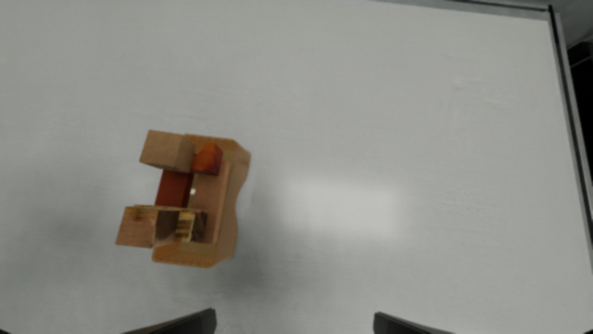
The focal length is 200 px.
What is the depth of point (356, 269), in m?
0.29
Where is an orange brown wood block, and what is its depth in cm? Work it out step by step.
Location: (202, 166)
Endpoints: (193, 156), (221, 161)
Span in pixels = sqrt((221 - 193)^2 + (161 - 156)^2) = 28 px
Real span ≈ 2.9 cm
Distance = focal length * real span / span in pixels = 200 * 2.9 / 28 = 20.7 cm
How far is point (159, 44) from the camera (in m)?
0.36
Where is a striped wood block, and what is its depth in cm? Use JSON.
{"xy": [192, 222], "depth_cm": 18.7}
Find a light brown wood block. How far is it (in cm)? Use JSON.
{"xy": [205, 189], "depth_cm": 22.3}
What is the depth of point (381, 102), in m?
0.34
